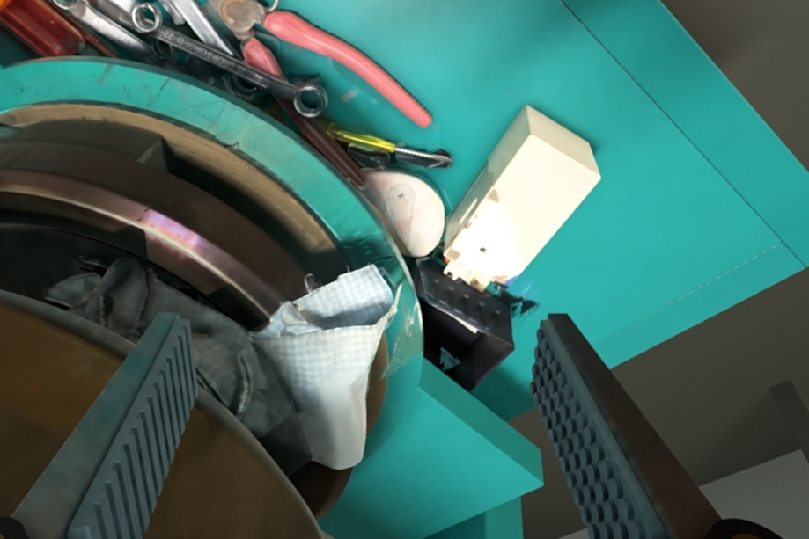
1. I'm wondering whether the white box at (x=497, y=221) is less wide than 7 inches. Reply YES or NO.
YES.
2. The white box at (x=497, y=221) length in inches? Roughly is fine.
~6 inches.
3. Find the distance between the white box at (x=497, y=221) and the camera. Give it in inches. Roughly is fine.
~19 inches.
